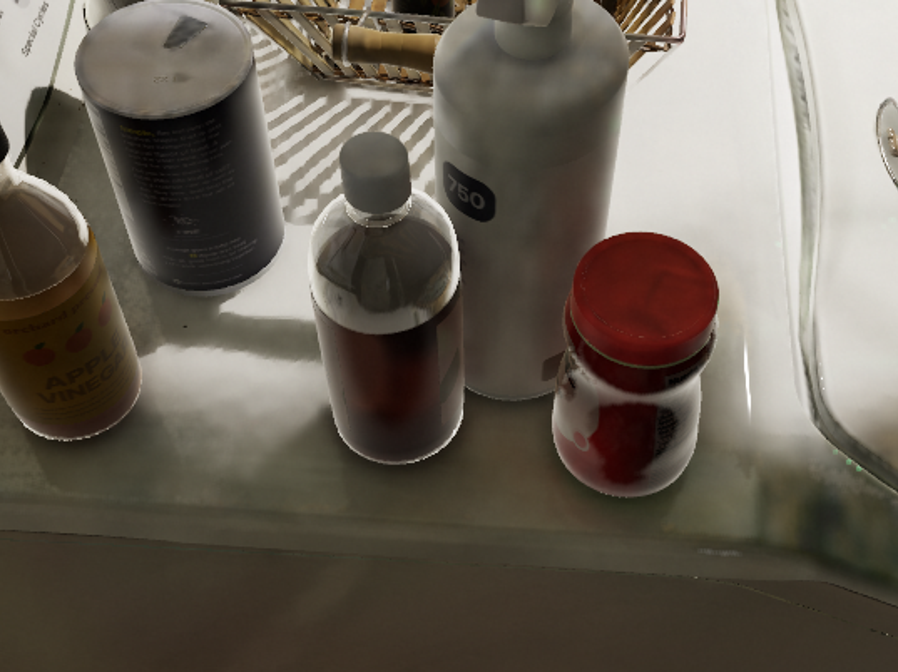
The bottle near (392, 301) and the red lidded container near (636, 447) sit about 13.8 cm from each other.
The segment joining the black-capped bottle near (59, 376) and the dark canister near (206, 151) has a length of 12.9 cm.
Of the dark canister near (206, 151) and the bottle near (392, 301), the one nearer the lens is the bottle.
